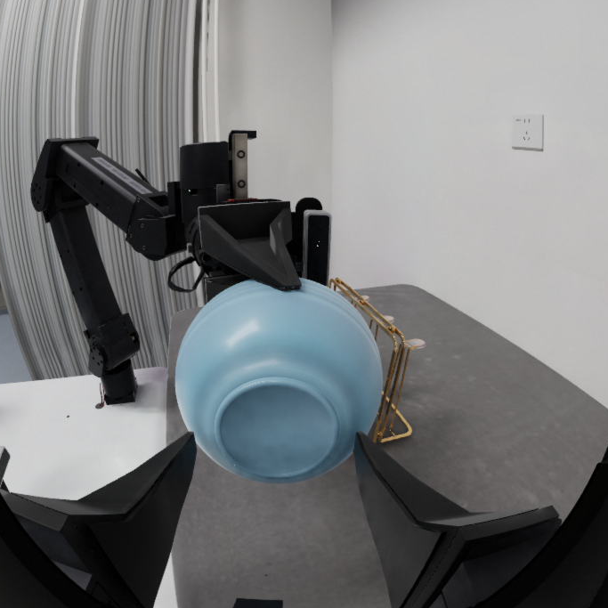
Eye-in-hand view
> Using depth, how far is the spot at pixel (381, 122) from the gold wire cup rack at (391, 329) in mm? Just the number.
1041
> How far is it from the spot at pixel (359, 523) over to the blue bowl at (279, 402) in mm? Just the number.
283
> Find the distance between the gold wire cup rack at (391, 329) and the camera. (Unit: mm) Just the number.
375
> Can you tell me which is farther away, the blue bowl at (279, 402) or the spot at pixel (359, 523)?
spot at pixel (359, 523)
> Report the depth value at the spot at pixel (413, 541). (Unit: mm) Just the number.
66
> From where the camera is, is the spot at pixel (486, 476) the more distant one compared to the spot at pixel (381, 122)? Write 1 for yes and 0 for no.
0
